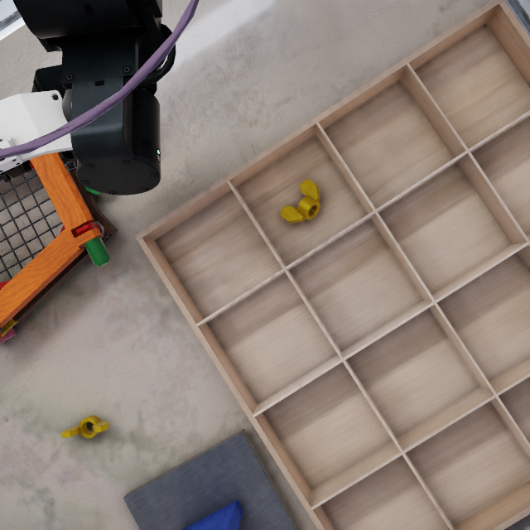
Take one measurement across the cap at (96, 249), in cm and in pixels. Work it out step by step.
Real size ≈ 3.0 cm
Endpoints: (91, 239), (104, 264)
Size in the image = sqrt((104 - 91)^2 + (264 - 239)^2) = 28 px
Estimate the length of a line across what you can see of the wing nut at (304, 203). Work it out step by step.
Real size ≈ 4.9 cm
Endpoints: (290, 223), (317, 187)
Size in the image = sqrt((317 - 290)^2 + (223 - 187)^2) = 45 px
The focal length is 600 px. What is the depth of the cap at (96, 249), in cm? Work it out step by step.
Distance from the camera = focal length * real size / size in the image = 600 * 3.0 / 28 = 64.3 cm
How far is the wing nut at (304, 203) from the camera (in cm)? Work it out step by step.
Distance from the camera = focal length * real size / size in the image = 600 * 4.9 / 45 = 65.3 cm
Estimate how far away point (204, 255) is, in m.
0.666
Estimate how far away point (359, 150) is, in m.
0.654
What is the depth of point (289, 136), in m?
0.614
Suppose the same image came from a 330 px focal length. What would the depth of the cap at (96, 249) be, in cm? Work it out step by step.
Distance from the camera = focal length * real size / size in the image = 330 * 3.0 / 28 = 35.4 cm
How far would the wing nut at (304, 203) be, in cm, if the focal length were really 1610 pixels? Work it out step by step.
Distance from the camera = focal length * real size / size in the image = 1610 * 4.9 / 45 = 175.3 cm
